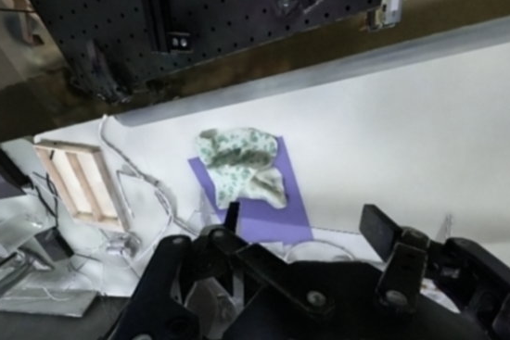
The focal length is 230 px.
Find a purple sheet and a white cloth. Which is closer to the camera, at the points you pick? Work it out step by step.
Purple sheet: pixel (293, 212), depth ≈ 61.4 cm
White cloth: pixel (248, 150), depth ≈ 53.3 cm
Depths: 53.3 < 61.4
Answer: white cloth
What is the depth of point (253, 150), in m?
0.532
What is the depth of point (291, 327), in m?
0.068
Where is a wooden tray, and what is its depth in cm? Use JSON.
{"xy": [90, 186], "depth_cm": 71.4}
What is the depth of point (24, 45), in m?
1.262
